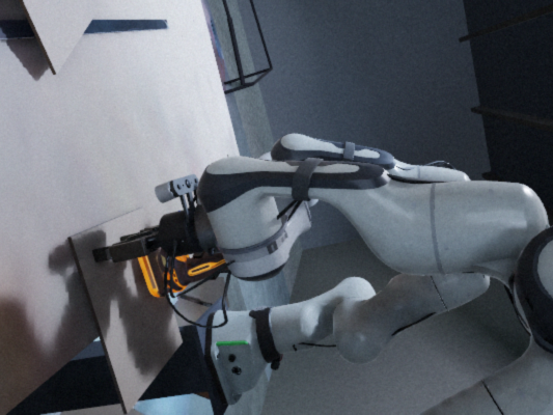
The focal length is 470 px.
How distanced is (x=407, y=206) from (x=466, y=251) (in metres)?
0.078

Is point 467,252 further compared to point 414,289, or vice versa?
point 414,289

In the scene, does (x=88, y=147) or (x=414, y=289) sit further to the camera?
(x=414, y=289)

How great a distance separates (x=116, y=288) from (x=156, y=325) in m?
0.143

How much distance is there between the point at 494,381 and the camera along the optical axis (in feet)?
1.496

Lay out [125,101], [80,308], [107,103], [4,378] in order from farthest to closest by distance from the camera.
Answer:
[125,101] > [107,103] > [80,308] > [4,378]

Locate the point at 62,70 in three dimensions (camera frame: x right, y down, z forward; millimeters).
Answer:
(-368, -237, 802)

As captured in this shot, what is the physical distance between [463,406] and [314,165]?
1.000 ft

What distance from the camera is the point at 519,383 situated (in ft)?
1.430

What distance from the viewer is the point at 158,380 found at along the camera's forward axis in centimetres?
114.7

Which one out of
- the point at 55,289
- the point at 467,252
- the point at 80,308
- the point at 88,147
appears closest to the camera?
the point at 467,252

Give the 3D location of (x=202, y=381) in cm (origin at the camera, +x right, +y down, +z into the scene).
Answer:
(-17.8, 41.9, 112.6)

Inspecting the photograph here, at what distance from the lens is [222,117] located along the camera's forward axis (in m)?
1.716

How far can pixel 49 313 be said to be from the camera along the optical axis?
2.116 ft

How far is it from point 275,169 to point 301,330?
574mm

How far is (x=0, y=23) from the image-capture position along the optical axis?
66.8 cm

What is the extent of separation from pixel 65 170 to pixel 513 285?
2.158 feet

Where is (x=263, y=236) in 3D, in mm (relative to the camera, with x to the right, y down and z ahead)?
(-18, 38, 628)

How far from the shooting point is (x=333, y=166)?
579 millimetres

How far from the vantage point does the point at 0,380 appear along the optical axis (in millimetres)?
545

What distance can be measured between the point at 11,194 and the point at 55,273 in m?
0.128

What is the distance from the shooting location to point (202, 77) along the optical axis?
158.7 centimetres

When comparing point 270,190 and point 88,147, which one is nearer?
point 270,190
